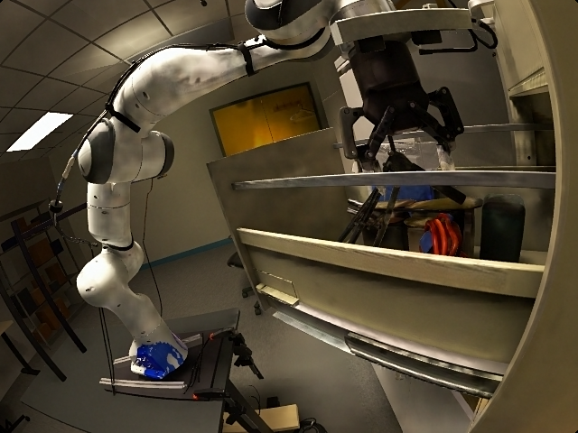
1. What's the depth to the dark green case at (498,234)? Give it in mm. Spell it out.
two hundred eighty-seven millimetres
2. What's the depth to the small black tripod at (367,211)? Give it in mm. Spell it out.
three hundred eighty-seven millimetres
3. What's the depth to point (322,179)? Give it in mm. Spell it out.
two hundred sixty-two millimetres
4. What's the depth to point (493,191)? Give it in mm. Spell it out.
three hundred fifty-six millimetres
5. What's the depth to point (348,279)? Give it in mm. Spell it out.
two hundred seventy-six millimetres
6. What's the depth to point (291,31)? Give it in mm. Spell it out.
two hundred forty-two millimetres
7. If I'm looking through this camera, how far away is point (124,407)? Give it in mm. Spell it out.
four hundred eighty millimetres
